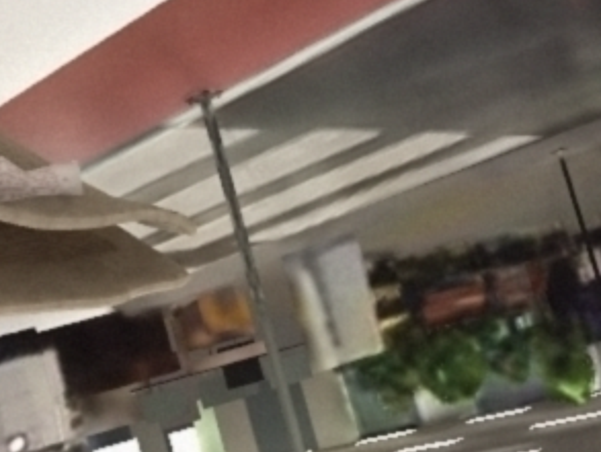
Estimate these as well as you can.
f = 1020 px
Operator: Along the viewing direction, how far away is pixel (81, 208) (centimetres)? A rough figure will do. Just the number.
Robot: 23
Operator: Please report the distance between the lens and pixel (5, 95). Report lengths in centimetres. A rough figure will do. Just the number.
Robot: 56
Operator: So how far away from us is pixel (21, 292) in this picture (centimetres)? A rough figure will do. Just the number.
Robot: 22
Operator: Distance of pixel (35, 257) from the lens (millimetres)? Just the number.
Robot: 246
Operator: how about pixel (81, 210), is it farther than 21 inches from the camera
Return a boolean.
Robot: False
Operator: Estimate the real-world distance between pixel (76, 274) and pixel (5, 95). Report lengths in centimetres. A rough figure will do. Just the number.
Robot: 35
